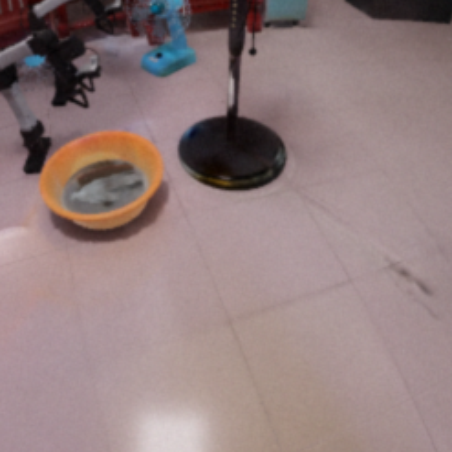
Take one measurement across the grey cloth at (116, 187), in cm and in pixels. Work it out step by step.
Real size ≈ 26.0 cm
Opposite edges: (69, 200), (142, 180)
Size in pixels = √((142 - 69)² + (200 - 180)²) = 76 px
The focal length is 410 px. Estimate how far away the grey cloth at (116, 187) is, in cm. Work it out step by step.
Depth = focal length · real size / size in pixels = 410 · 26.0 / 76 = 140.3 cm
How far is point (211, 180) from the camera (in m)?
1.382
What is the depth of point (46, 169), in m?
1.308
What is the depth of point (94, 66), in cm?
114.0
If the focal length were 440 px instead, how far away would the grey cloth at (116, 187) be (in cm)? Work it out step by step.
Depth = focal length · real size / size in pixels = 440 · 26.0 / 76 = 150.5 cm
